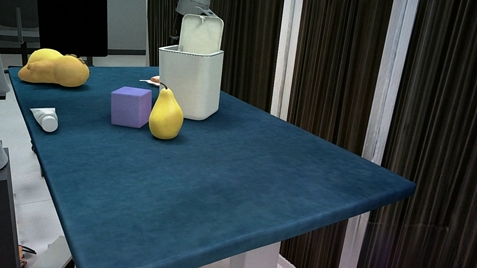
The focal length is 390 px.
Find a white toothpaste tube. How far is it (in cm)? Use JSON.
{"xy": [39, 117], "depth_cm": 81.3}
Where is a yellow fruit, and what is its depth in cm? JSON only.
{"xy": [167, 118], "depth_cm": 80.6}
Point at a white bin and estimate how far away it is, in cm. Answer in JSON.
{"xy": [190, 64], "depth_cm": 92.9}
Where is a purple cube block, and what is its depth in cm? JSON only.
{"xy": [124, 104], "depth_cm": 86.9}
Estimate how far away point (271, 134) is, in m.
0.929
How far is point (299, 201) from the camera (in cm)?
62.6
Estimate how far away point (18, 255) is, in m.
0.754
